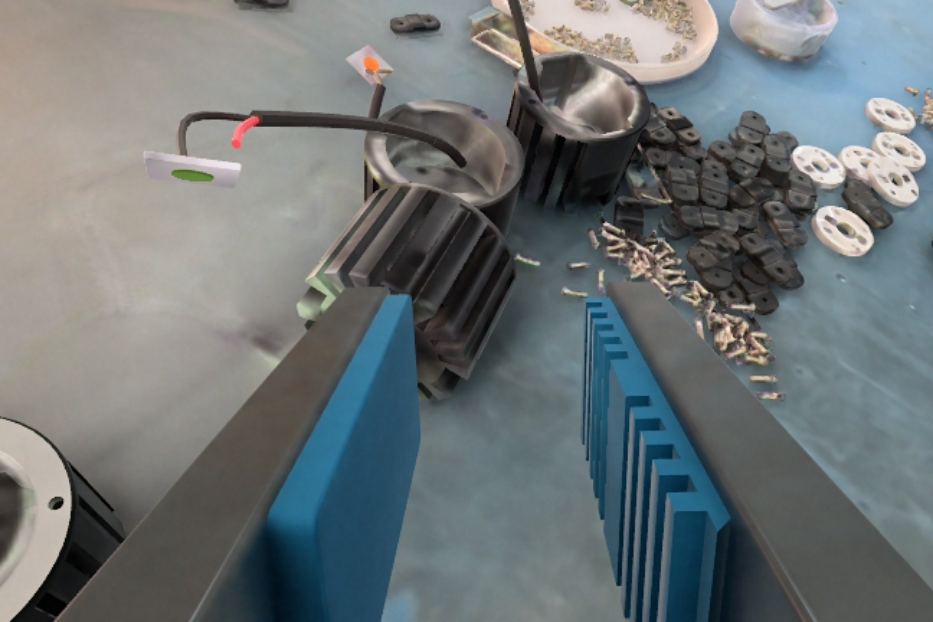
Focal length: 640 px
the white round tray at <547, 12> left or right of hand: Right.
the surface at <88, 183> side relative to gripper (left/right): Left.
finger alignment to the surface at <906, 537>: Right: 12.3 cm; down: 9.3 cm.
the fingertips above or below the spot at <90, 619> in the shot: Above.
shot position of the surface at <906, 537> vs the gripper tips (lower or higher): Lower.
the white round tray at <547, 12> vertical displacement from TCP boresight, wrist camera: Up: 7.4 cm.
